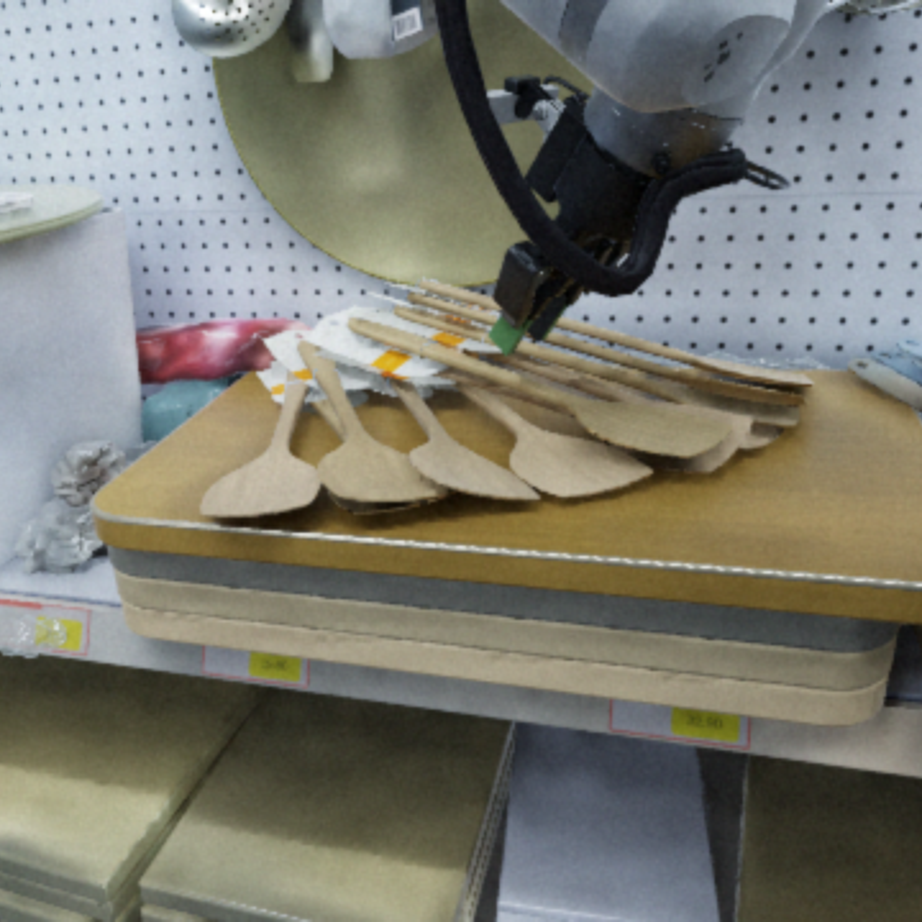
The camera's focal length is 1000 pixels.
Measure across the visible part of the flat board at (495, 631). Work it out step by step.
Real span ≈ 51.6 cm
Edge pixels: (120, 598), (890, 667)
Span in pixels = √((890 − 120)² + (667 − 598)²) = 773 px
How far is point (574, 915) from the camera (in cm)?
83.5
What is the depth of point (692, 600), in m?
0.597
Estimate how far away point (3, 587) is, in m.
0.869
